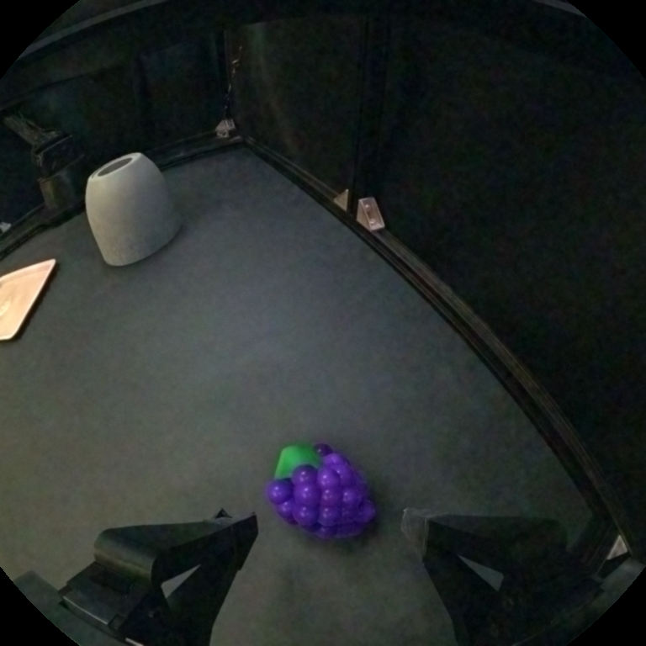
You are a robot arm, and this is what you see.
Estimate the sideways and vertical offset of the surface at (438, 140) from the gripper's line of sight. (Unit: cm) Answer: right 10.5 and up 26.9
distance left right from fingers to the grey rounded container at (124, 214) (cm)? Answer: left 22.2
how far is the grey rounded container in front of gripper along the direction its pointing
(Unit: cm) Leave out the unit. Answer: 10.5
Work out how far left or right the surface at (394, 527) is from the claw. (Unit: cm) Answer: right 4.2
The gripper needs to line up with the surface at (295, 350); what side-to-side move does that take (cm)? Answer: left 2.4
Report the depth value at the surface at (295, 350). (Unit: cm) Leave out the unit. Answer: 21.8
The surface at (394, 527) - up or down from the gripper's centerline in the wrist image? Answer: down
